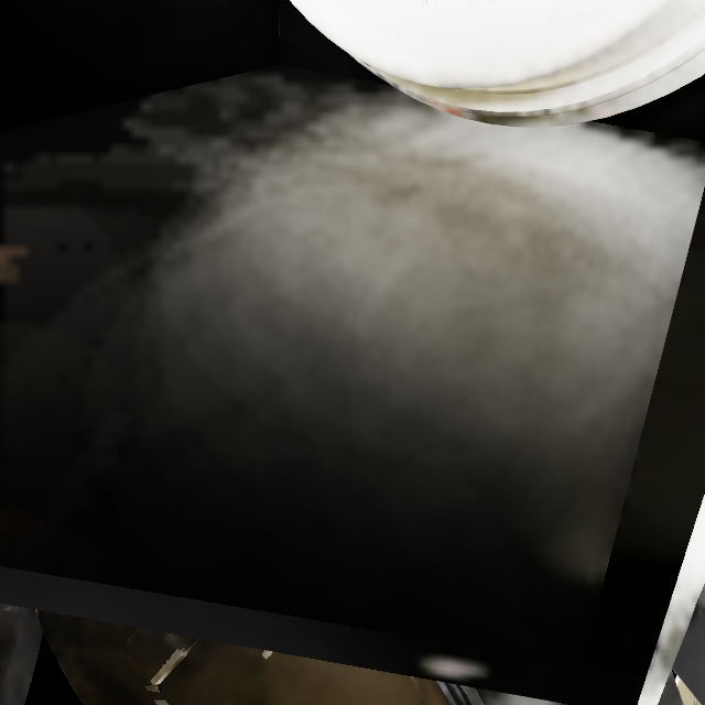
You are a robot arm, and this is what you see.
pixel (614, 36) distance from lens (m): 0.085
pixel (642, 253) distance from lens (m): 0.085
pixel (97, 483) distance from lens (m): 0.050
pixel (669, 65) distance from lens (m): 0.094
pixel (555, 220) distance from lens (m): 0.092
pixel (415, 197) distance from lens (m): 0.097
